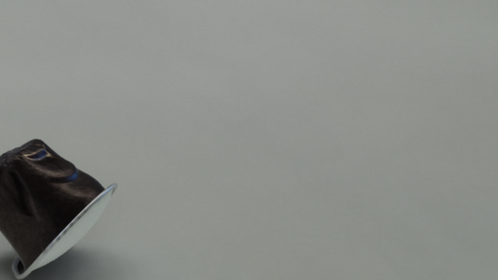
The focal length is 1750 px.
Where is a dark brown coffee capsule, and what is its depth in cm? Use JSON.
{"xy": [35, 220], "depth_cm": 46.1}
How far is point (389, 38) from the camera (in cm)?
70.6
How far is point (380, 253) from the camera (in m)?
0.505
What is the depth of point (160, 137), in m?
0.582
